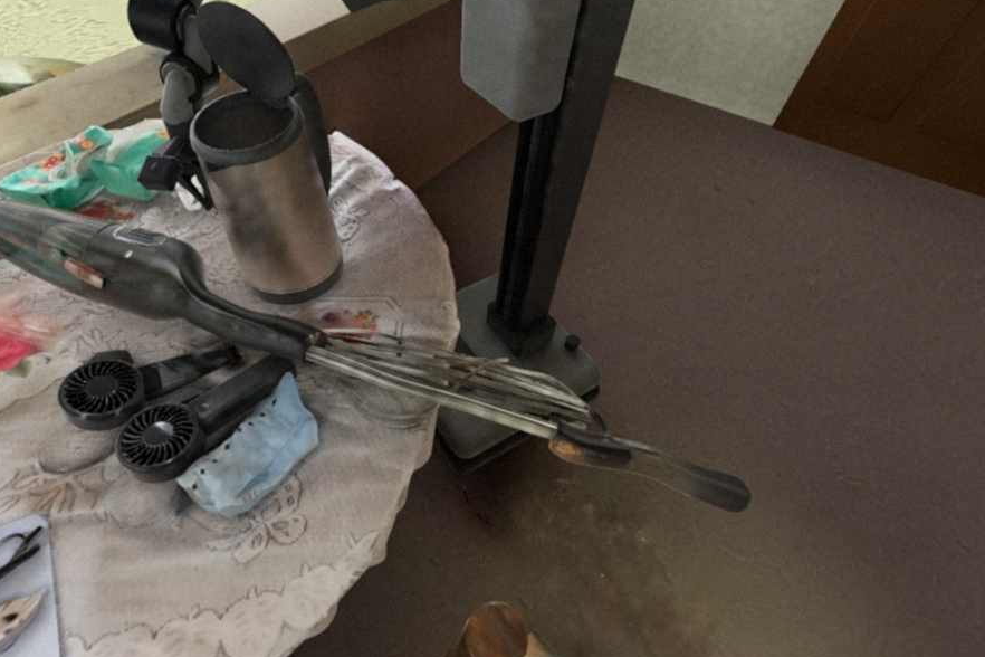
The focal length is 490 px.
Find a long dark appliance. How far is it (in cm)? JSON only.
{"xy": [116, 258], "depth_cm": 57.4}
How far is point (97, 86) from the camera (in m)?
1.106
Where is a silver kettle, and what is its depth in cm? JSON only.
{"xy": [293, 221], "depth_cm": 56.4}
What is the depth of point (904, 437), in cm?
138.0
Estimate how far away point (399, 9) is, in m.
1.435
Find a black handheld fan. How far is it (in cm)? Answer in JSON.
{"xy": [143, 439], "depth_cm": 50.0}
